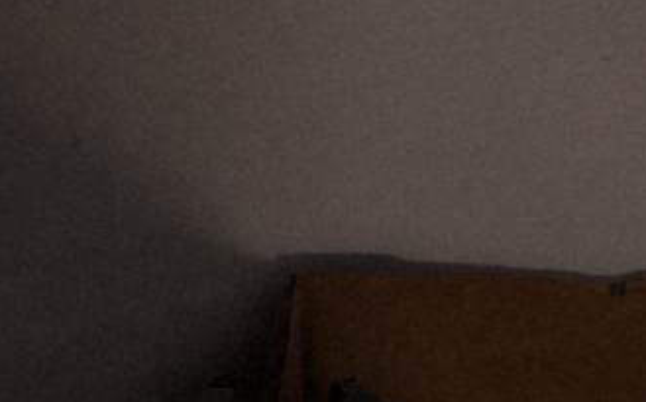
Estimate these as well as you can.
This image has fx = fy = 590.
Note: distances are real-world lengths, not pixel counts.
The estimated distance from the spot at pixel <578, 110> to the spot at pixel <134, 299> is 9.8 cm.
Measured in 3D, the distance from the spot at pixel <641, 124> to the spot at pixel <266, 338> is 10.1 cm.
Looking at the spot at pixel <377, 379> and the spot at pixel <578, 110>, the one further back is the spot at pixel <578, 110>.
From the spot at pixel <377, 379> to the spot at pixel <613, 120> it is 8.3 cm.
